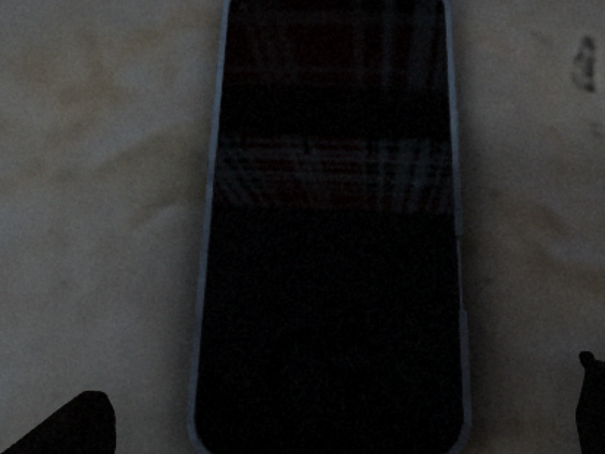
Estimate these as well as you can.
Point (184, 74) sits 0.168m from the camera.
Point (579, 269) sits 0.144m from the camera.
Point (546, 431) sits 0.134m from the camera.
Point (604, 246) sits 0.145m from the camera.
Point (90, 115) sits 0.167m from the camera.
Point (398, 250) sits 0.137m from the camera.
